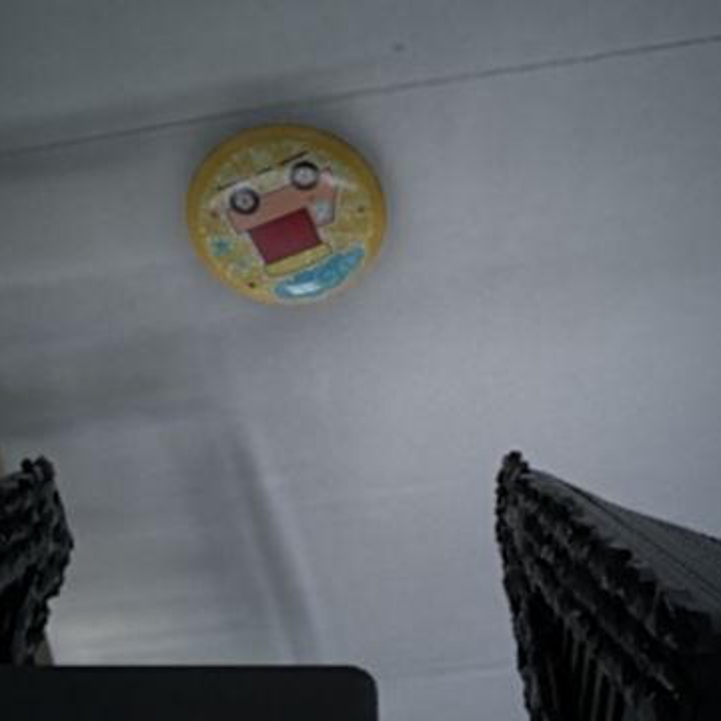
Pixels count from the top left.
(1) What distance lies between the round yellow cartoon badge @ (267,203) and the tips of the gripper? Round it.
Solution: 3 in
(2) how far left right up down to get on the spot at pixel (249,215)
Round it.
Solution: 0 in left, 1 in up
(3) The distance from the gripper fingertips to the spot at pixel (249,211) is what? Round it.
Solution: 3 in
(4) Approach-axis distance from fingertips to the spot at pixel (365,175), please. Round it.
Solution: 3 in
